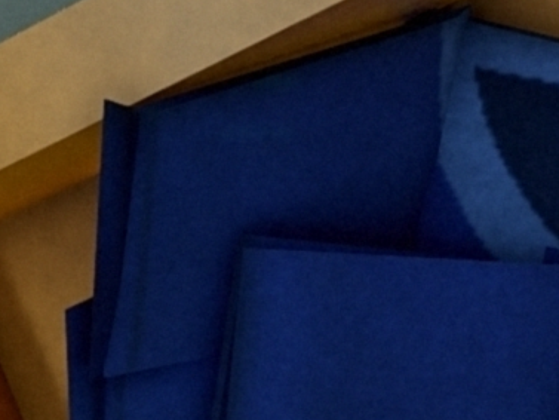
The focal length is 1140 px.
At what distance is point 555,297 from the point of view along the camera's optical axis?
237 mm

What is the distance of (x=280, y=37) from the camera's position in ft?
0.684

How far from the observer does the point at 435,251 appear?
0.256 m

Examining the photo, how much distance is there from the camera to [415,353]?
0.233 m

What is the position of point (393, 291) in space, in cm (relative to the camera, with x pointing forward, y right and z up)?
(23.0, 2.3, -1.6)

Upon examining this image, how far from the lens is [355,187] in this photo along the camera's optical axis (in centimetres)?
24.3

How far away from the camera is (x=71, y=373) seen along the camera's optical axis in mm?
223

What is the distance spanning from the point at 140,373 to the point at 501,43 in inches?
4.11

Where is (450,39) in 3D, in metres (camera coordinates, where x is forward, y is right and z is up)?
(0.246, 0.037, 0.037)

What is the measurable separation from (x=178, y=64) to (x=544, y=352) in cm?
9.8

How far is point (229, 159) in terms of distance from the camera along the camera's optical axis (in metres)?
0.222

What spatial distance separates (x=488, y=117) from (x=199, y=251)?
0.073 meters

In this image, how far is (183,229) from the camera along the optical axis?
22.0 cm

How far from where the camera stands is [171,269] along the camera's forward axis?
221 millimetres

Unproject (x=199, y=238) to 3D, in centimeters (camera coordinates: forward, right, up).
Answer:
(22.3, -1.6, -0.5)
